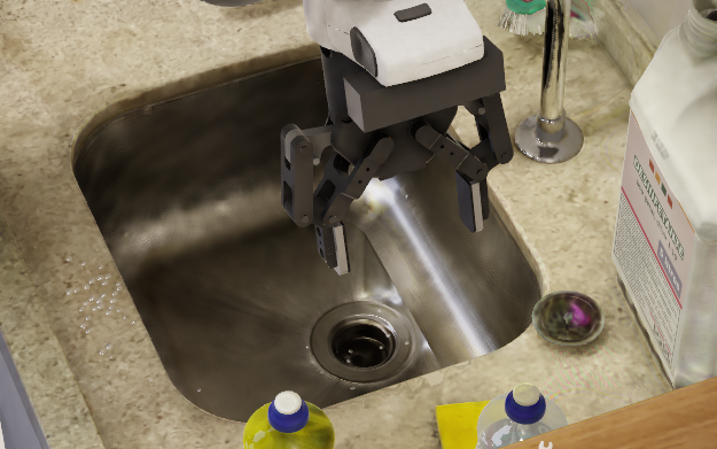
Query: Which is closer: the spot at (497, 248), the spot at (290, 401)?
[A] the spot at (497, 248)
[B] the spot at (290, 401)
Result: [B]
Query: What is the depth separation between the spot at (684, 138) and the chrome faucet near (552, 144), the farther of the two?
[A] 0.53 m
[B] 0.09 m
[C] 0.17 m
[D] 0.30 m
Result: [D]
Query: I want to know how far the sink drain strainer near (553, 319) is from the camera.
[A] 1.86 m
[B] 0.98 m
Result: [A]
Query: Say how far the sink drain strainer near (553, 319) is from the chrome faucet near (552, 144).
[A] 0.19 m
[B] 0.39 m
[C] 0.81 m
Result: [A]
Query: Work out how far the spot at (651, 103) is from the camera's viewpoint.
[A] 1.71 m
[B] 3.39 m
Result: [A]
Query: Give me the range from the camera to the spot at (77, 145).
[A] 3.00 m
[B] 2.00 m
Result: [B]
Query: I'd like the distance from the camera to the spot at (209, 37).
[A] 3.60 m
[B] 1.19 m
[C] 0.68 m
[D] 2.07 m
Result: [D]
Query: what's the real distance the spot at (651, 103) to the spot at (290, 401)
[A] 0.37 m
[B] 0.61 m
Result: [A]
